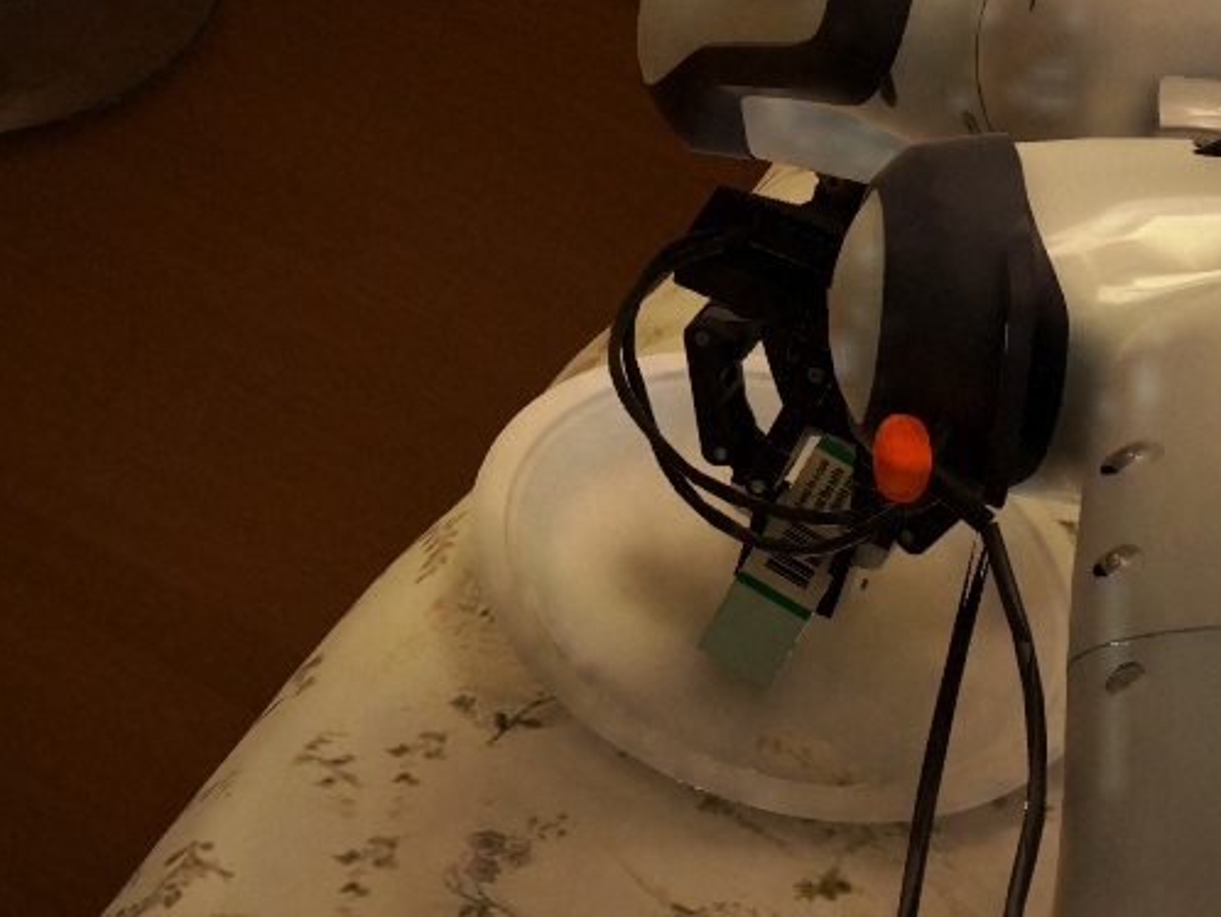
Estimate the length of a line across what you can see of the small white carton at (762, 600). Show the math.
Real span ≈ 3.2 cm
Edges: (733, 583), (806, 626)
Apparent span = √((806 - 733)² + (626 - 583)²) = 85 px
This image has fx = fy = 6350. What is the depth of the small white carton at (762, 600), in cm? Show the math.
Depth = focal length × real span / apparent span = 6350 × 3.2 / 85 = 239.1 cm
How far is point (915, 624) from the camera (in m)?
2.483
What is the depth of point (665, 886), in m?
2.358
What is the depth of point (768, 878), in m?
2.365
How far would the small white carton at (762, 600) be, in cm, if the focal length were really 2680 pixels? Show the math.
Depth = focal length × real span / apparent span = 2680 × 3.2 / 85 = 100.9 cm
